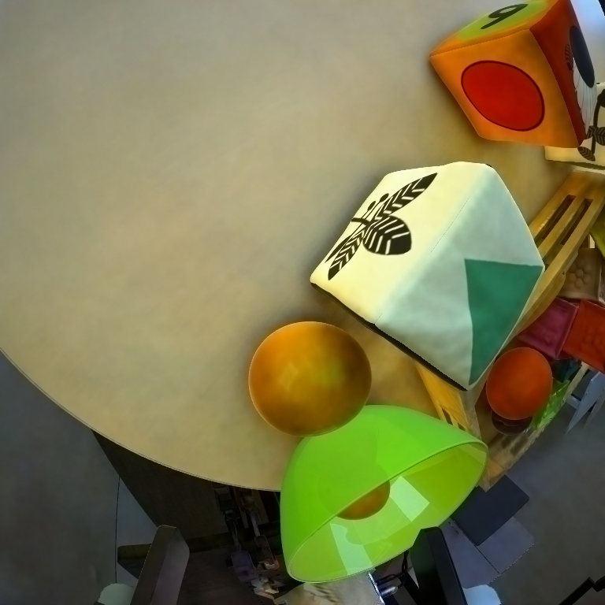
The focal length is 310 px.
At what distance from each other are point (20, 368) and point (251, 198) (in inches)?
6.44

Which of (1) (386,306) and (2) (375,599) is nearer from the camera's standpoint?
(1) (386,306)

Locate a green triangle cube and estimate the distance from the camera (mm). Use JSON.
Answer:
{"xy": [463, 250], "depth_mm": 98}

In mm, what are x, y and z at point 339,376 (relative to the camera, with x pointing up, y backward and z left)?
(-33, -135, -16)

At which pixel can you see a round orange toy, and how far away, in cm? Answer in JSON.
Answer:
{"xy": [510, 387], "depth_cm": 22.7}

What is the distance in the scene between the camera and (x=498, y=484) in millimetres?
1312

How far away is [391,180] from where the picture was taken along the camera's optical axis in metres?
0.144

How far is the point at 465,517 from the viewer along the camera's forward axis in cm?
125.3

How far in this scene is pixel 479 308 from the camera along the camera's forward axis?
0.109 m

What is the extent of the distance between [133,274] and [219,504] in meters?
0.346

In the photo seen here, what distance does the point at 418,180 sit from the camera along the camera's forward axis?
12.1cm

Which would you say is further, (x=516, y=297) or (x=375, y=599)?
(x=375, y=599)

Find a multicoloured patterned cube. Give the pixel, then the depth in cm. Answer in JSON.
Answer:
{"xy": [531, 71], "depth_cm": 9.7}

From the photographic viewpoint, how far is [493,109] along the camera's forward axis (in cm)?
14.2

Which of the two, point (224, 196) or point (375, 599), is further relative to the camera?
point (375, 599)

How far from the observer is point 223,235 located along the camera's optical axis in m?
0.147

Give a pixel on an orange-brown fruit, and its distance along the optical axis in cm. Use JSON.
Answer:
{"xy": [292, 382], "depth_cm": 13.2}

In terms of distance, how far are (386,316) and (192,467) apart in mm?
178

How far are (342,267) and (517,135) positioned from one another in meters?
0.150

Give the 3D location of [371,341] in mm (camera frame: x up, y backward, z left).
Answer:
(-26, -205, -46)

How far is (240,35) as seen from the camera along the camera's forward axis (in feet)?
0.366
